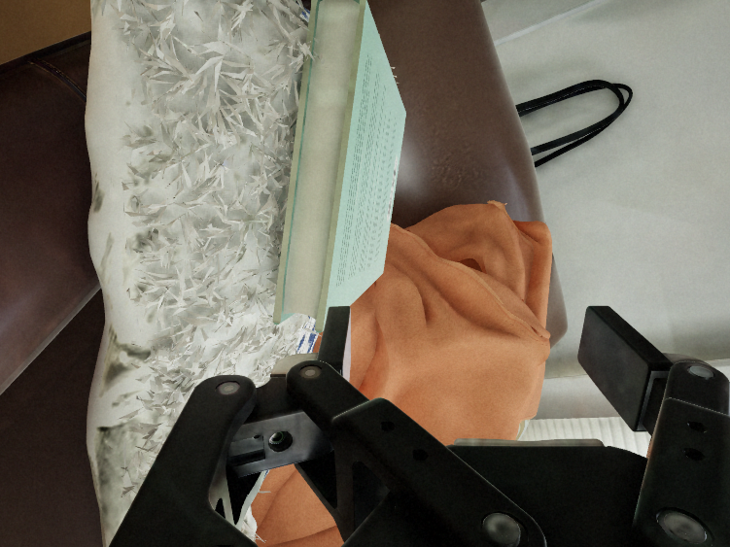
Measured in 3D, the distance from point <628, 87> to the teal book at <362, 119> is 113.3 centimetres.
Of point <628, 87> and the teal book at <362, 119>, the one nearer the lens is the teal book at <362, 119>.
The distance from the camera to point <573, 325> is 111.1 centimetres.
